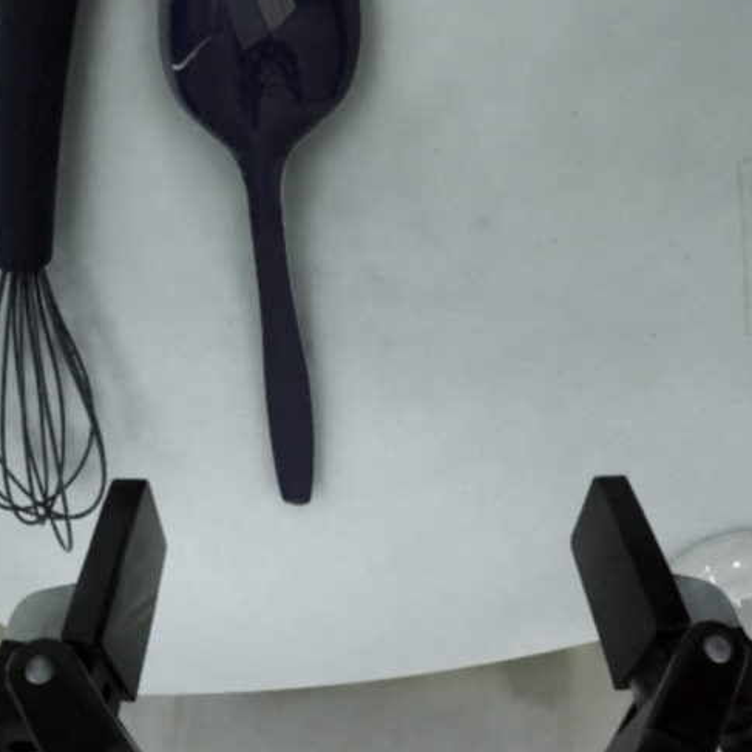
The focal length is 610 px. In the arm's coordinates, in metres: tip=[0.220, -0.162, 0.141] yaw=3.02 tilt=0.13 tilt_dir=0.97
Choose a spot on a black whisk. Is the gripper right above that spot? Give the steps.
Black whisk: pixel (50, 16)
Spot straight below the gripper: (376, 250)
Error right in the image ≈ -0.085 m
Error up in the image ≈ 0.084 m
Image right, in the arm's axes = (cos(yaw), sin(yaw)) = (cos(3.02), sin(3.02)) = (-0.993, 0.121)
Image up, in the arm's axes = (-sin(yaw), cos(yaw)) = (-0.121, -0.993)
Move = error right × image right + error up × image up = -0.085 × (-0.993, 0.121) + 0.084 × (-0.121, -0.993) = (0.074, -0.094) m
Target = tip + move = (0.220, -0.162) + (0.074, -0.094) = (0.294, -0.256) m
Distance to move = √(0.074² + (-0.094)²) = 0.120 m
Lined up (within 0.02 m)? 0.120 ≥ 0.02, so no
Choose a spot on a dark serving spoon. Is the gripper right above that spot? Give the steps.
Dark serving spoon: pixel (278, 14)
Spot straight below the gripper: (376, 250)
Error right in the image ≈ -0.025 m
Error up in the image ≈ 0.080 m
Image right, in the arm's axes = (cos(yaw), sin(yaw)) = (cos(3.02), sin(3.02)) = (-0.993, 0.121)
Image up, in the arm's axes = (-sin(yaw), cos(yaw)) = (-0.121, -0.993)
Move = error right × image right + error up × image up = -0.025 × (-0.993, 0.121) + 0.080 × (-0.121, -0.993) = (0.015, -0.082) m
Target = tip + move = (0.220, -0.162) + (0.015, -0.082) = (0.235, -0.244) m
Distance to move = √(0.015² + (-0.082)²) = 0.083 m
Lined up (within 0.02 m)? 0.083 ≥ 0.02, so no
